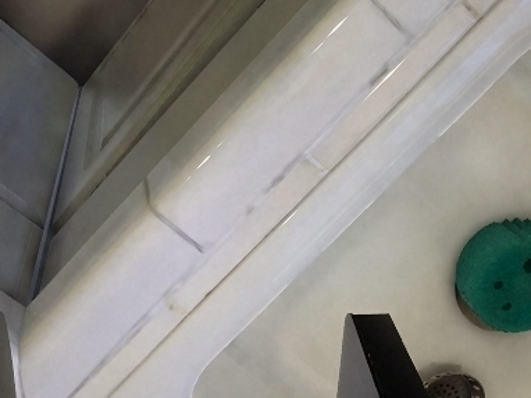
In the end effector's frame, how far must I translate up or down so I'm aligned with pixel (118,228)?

11.0 cm down

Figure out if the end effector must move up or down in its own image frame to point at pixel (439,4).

up

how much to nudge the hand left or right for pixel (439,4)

12.8 cm to the right

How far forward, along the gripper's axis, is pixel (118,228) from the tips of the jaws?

around 26.4 cm

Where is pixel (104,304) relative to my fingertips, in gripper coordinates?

4.6 cm to the left; 14.7 cm down; 24.4 cm forward

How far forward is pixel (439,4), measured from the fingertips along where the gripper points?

around 26.9 cm

